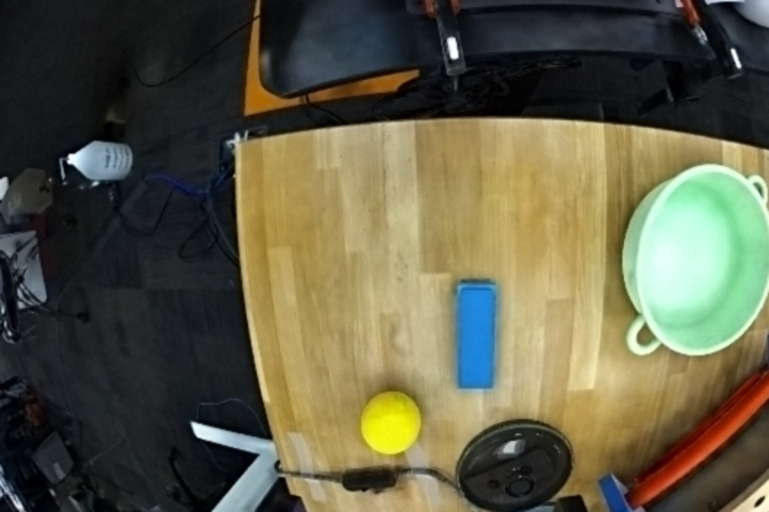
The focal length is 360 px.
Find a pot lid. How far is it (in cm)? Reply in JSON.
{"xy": [531, 467], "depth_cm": 29.7}
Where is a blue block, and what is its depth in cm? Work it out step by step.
Position in the image: (479, 366)
Endpoints: (458, 335), (494, 335)
Size in the image = 494 - 458 = 36 px
Physical size ≈ 3.0 cm
Distance = focal length · physical size / size in the image = 360 · 3.0 / 36 = 30.0 cm
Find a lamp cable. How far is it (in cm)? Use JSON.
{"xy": [354, 482], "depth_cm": 33.1}
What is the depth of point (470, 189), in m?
0.286
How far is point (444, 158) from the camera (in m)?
0.284
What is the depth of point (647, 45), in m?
0.244
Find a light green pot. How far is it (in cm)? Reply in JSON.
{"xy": [701, 216], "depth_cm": 26.5}
